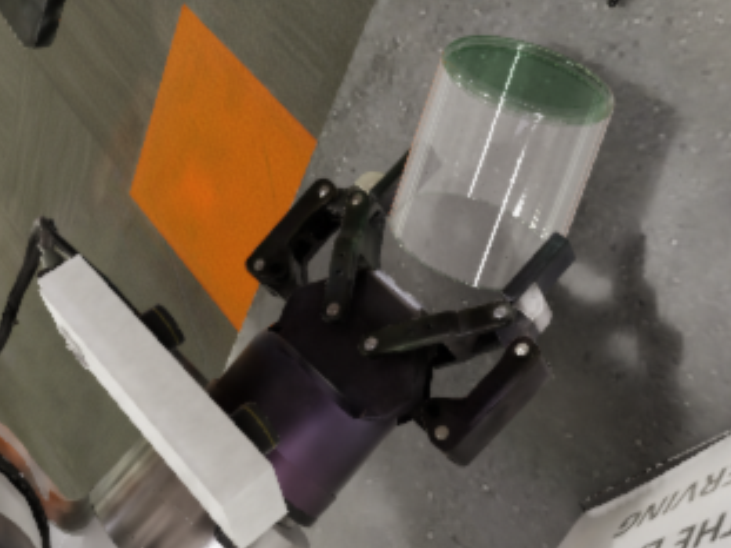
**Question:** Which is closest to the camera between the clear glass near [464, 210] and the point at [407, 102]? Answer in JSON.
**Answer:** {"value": "clear glass near [464, 210]"}

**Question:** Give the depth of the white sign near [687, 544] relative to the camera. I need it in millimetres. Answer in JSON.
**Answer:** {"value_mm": 405}

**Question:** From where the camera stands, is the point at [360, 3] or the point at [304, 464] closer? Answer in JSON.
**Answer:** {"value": "point at [304, 464]"}

